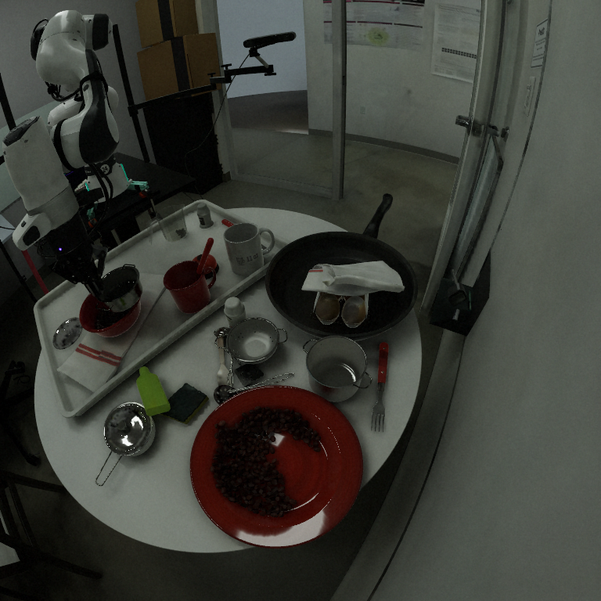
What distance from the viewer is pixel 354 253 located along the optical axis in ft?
2.35

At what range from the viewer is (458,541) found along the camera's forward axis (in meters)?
0.23

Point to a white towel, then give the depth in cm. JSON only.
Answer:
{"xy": [335, 275], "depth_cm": 52.1}

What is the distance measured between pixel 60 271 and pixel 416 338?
0.70 metres

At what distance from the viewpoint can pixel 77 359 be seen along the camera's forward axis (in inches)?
20.41

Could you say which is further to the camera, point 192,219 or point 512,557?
point 192,219

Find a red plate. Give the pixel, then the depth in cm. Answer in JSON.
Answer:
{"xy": [336, 467], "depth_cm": 39.0}

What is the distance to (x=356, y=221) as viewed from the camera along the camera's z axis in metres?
2.15

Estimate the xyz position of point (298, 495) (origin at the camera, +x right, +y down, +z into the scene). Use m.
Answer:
(-0.003, 0.282, 0.371)

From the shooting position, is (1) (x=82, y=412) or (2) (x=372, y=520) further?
(2) (x=372, y=520)

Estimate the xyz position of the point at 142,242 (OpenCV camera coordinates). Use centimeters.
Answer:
(-48.2, -17.5, 81.7)

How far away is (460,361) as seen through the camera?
2.281 ft

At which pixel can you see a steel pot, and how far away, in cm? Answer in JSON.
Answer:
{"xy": [120, 291], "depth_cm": 54.5}

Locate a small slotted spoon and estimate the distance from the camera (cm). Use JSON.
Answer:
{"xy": [222, 387], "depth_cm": 49.0}

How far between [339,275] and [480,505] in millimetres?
406

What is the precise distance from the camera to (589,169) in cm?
21.0

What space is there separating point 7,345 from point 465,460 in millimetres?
2612

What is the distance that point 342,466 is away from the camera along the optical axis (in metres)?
0.39

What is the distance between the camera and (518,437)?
0.24 m

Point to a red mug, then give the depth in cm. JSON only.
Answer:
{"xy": [199, 293], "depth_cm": 58.6}

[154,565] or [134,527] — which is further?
[154,565]

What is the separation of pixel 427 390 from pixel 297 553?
0.80 m
